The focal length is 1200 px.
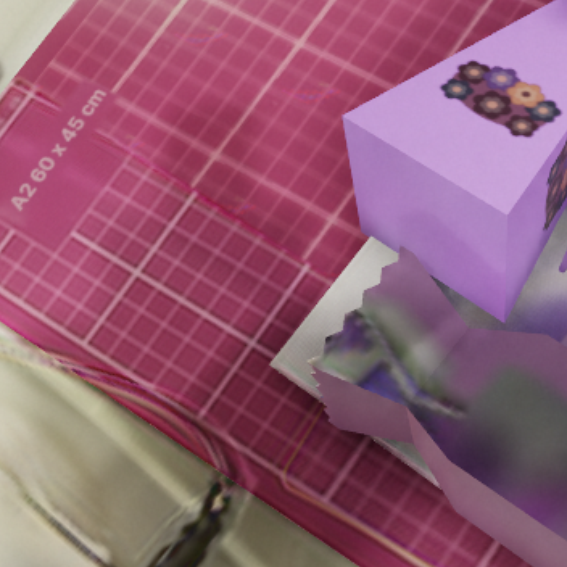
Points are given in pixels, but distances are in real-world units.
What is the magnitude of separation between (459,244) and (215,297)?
9.0 centimetres

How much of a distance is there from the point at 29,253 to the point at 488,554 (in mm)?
188

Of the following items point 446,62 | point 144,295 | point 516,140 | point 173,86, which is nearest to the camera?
point 516,140

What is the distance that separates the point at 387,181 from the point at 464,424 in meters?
0.079

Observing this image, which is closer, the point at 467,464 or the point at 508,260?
the point at 467,464

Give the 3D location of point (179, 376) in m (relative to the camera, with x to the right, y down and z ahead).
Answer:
(-0.033, 0.030, 0.386)

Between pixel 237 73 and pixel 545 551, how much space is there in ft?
0.672

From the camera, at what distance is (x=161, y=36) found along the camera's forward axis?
442 millimetres

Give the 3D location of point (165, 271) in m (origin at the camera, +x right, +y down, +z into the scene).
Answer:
(-0.039, -0.004, 0.403)

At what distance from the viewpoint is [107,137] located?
43.0 cm

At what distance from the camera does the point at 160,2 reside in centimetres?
44.8

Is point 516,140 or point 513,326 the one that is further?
point 513,326

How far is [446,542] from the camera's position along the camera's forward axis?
0.343m

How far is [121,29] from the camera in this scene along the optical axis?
0.447 meters

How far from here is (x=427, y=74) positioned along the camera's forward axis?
349mm

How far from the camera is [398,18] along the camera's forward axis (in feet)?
1.376

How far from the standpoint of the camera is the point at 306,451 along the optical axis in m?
0.365
